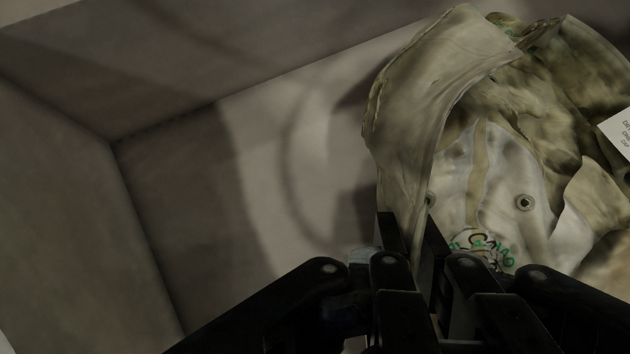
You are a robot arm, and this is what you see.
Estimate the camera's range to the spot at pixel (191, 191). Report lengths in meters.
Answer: 0.240 metres.
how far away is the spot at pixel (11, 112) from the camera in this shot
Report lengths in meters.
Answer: Somewhere near 0.152 metres.
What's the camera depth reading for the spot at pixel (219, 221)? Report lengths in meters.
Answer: It's 0.237 metres away.
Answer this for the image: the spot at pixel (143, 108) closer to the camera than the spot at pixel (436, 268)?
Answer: Nope.
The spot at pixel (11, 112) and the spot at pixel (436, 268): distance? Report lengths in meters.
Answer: I'd say 0.161 metres.
